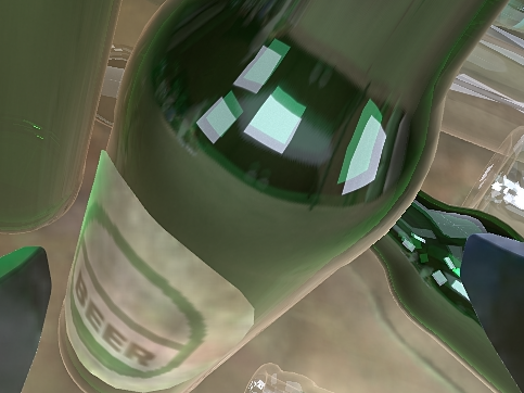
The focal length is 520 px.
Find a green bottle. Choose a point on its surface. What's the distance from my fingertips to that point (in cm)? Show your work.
Where the fingertips would meet: pixel (254, 264), depth ≈ 11.1 cm
Green bottle: pixel (254, 123), depth ≈ 8.1 cm
Ahead = object depth − fingertip depth = 8.1 − 11.1 = -3.0 cm
Right of the fingertips ≈ -0.3 cm
Down from the fingertips ≈ -2.3 cm
Total distance = √(ahead² + right² + down²) = √((-3.0)² + (-0.3)² + (-2.3)²) = 3.8 cm
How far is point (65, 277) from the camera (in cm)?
23.4
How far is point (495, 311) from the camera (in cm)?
9.7
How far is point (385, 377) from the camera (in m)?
0.26
